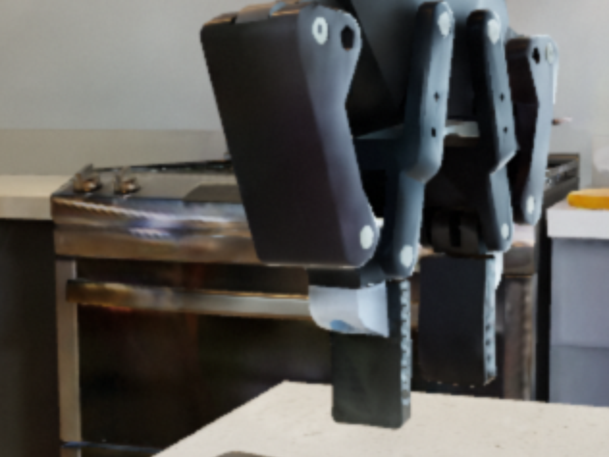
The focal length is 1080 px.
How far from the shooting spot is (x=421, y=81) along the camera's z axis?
258 mm

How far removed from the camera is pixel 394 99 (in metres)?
0.260

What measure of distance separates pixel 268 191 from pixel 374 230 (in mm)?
26

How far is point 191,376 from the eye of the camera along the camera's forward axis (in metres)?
1.639

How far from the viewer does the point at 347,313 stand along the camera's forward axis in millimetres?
257

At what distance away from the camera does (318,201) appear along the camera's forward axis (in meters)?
0.236

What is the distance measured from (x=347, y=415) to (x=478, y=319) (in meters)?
0.052

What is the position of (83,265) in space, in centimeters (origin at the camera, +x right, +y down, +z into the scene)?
(-33.5, 5.6, 168.3)

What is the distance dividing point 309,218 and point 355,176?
0.046 feet

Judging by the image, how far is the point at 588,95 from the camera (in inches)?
81.86

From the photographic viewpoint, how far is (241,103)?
0.778 feet

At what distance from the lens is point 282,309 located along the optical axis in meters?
1.516

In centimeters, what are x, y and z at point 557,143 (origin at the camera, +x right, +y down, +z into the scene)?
(50.2, -16.8, 210.8)

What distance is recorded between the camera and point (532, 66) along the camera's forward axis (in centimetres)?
31.5

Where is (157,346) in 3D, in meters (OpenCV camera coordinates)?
(-0.221, 0.178, 1.654)
